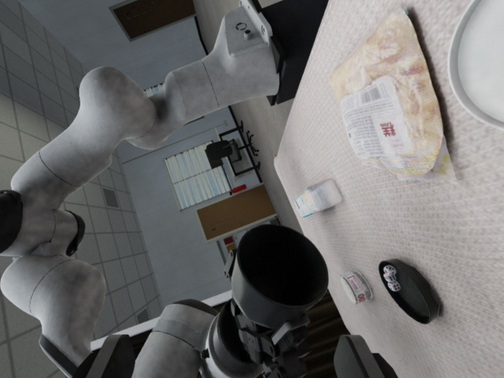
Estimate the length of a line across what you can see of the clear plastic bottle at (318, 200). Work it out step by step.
Physical size ~ 5.0 cm
Opposite edges: (312, 185), (322, 210)
Apparent size = sqrt((322 - 312)**2 + (210 - 185)**2) = 27 px
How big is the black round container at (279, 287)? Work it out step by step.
Physical size ~ 8.5 cm
Opposite edges: (237, 304), (312, 242)
Apparent size = sqrt((312 - 237)**2 + (304 - 242)**2) = 97 px
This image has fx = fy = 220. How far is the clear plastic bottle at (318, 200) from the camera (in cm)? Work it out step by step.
Depth = focal length * physical size / apparent size = 220 * 5.0 / 27 = 40.7 cm
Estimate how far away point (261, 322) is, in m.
0.175
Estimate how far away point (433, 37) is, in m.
0.165
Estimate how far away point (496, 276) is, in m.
0.186
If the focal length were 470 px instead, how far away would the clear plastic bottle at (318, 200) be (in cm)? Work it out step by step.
Depth = focal length * physical size / apparent size = 470 * 5.0 / 27 = 87.0 cm
